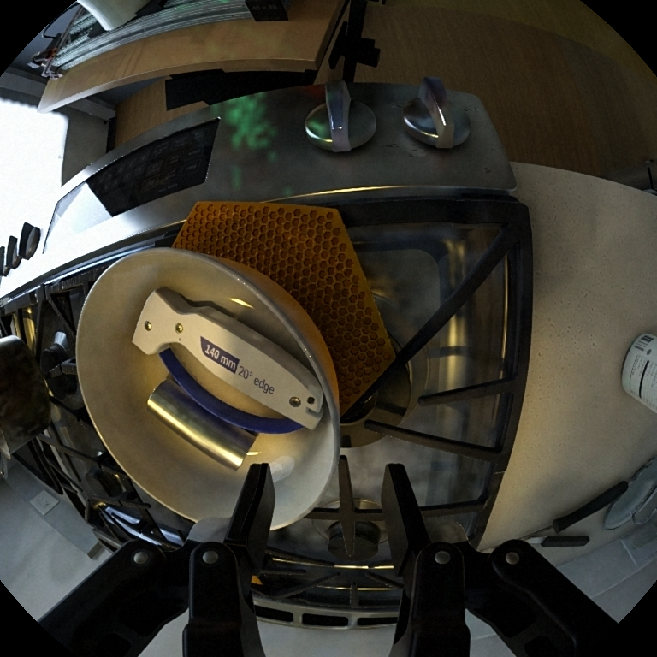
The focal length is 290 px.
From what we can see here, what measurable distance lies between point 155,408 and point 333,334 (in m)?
0.135

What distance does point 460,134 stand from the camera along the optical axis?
148 millimetres

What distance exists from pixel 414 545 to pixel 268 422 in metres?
0.143

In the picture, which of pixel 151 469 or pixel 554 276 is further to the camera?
pixel 554 276

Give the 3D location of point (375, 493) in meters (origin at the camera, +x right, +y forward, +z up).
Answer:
(0.057, 0.305, -0.201)

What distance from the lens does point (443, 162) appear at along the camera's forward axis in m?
0.161

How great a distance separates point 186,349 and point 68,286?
18.8 cm

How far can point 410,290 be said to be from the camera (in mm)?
244

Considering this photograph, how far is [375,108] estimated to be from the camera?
0.174m

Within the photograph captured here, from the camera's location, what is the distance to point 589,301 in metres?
0.187

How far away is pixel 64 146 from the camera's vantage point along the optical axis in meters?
0.775

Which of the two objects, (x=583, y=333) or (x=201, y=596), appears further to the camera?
(x=583, y=333)

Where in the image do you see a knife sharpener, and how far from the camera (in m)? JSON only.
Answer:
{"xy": [254, 357], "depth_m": 0.159}

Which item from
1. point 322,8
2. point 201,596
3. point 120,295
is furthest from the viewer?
point 322,8

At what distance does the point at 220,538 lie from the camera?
2.39 inches

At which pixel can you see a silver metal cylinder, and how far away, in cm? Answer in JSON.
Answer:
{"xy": [166, 398], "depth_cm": 17.2}

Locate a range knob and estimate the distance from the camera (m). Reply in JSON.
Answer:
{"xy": [439, 125], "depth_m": 0.144}

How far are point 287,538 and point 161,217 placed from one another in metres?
0.450

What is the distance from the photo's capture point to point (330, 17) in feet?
0.566

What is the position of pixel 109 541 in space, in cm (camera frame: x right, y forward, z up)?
(-47.8, 36.2, -46.5)
